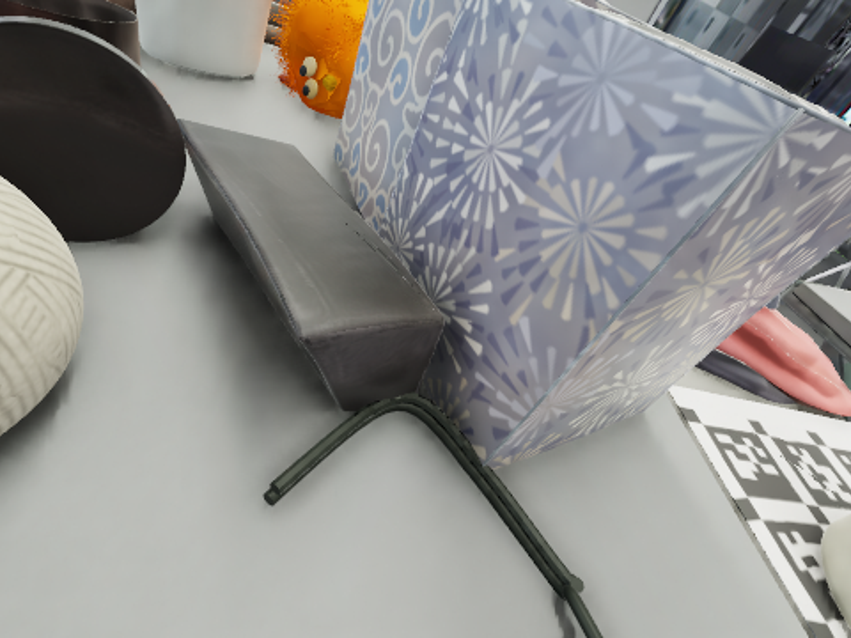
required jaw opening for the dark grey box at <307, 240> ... 0.05 m
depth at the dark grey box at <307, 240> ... 0.14 m
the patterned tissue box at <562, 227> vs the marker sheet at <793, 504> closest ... The patterned tissue box
